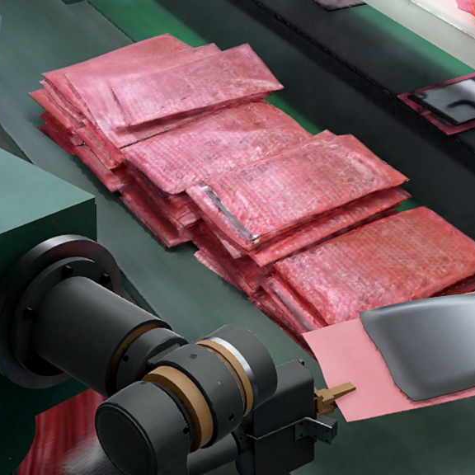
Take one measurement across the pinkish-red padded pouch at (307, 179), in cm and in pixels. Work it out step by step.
Physical span ~ 28.1 cm
Opposite edges: (222, 211), (375, 155)
Span in pixels = sqrt((375 - 222)**2 + (211 - 155)**2) = 163 px
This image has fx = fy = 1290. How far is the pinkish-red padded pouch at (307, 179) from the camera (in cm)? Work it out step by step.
Distance from the camera = focal length * physical span / span in pixels = 1290 * 28.1 / 163 = 222.4 cm
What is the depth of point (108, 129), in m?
2.317
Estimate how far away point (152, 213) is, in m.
2.213
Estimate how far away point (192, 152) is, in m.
2.212
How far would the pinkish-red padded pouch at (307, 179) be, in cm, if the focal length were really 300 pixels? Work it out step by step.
Distance from the camera = focal length * physical span / span in pixels = 300 * 28.1 / 163 = 51.7 cm
